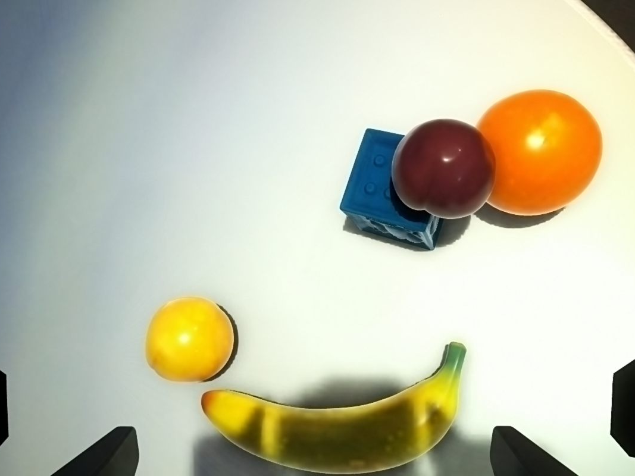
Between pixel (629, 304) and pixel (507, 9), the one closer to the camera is pixel (629, 304).
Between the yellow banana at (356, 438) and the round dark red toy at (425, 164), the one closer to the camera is the round dark red toy.
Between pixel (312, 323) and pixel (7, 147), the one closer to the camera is pixel (312, 323).
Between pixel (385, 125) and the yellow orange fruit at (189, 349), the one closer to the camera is the yellow orange fruit at (189, 349).
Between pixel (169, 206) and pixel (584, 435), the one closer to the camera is pixel (584, 435).
